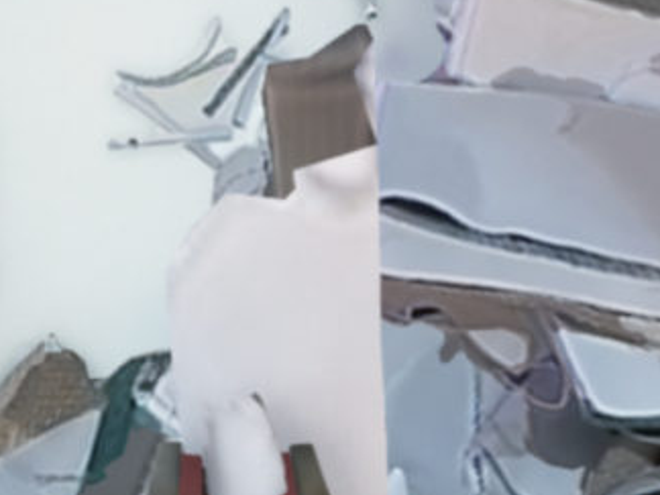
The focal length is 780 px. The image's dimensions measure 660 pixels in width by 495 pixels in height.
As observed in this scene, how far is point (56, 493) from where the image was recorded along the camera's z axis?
0.337m

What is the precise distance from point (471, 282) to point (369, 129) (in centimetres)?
26.2

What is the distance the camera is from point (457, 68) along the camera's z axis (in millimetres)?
376

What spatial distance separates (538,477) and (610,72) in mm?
198

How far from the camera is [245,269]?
0.103m

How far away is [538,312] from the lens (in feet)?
1.196

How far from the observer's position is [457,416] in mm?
396

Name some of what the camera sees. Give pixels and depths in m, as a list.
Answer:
- thin grey strip (218, 47): 0.400 m
- brown textured scrap (47, 404): 0.356 m

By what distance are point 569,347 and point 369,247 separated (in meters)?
0.278

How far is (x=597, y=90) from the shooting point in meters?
0.354

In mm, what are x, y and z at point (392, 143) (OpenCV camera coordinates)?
(28, -48, 378)

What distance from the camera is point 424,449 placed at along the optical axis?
1.263ft

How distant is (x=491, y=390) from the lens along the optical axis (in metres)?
0.398

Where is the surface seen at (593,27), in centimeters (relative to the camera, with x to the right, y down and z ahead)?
(10.6, -9.0, 34.6)
